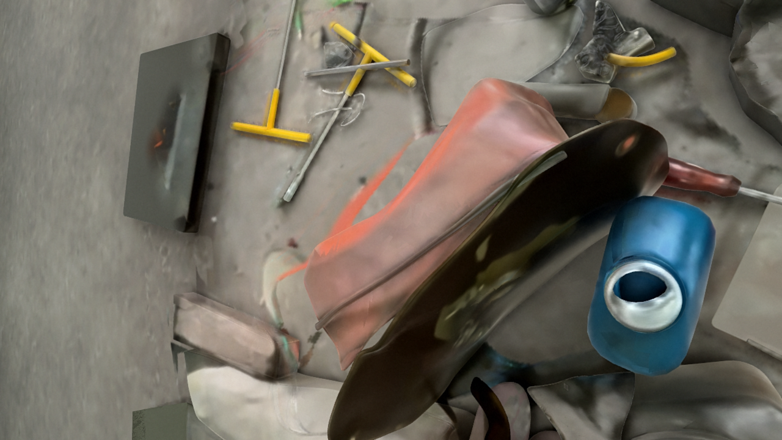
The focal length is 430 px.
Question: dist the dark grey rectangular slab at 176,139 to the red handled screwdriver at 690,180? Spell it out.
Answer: eight hundred fifty-two millimetres

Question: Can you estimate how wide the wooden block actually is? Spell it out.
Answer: seventy-eight millimetres

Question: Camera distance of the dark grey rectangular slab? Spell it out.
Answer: eight hundred sixty-five millimetres

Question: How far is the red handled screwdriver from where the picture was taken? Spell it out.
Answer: three hundred ninety-one millimetres

